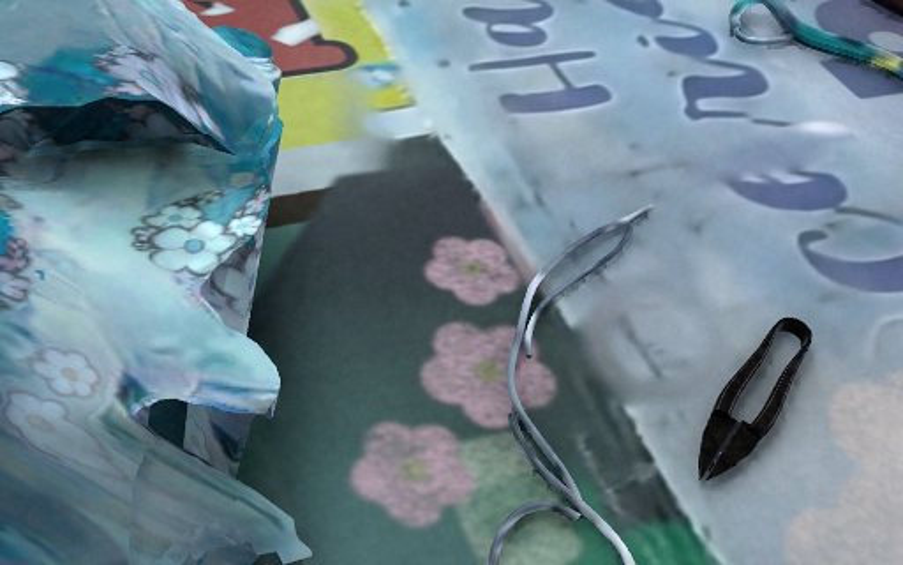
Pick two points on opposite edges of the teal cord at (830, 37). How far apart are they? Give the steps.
Physical size ≈ 10.4 cm
Edges: (730, 13), (893, 53)
Size in pixels = √((893 - 730)² + (53 - 13)²) = 168 px
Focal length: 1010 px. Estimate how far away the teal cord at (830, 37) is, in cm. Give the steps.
Distance = focal length · physical size / size in pixels = 1010 · 10.4 / 168 = 62.5 cm
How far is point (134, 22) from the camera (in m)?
0.280
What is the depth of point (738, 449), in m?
0.396
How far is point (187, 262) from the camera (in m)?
0.264
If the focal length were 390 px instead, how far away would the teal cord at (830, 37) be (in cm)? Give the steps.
Distance = focal length · physical size / size in pixels = 390 · 10.4 / 168 = 24.1 cm
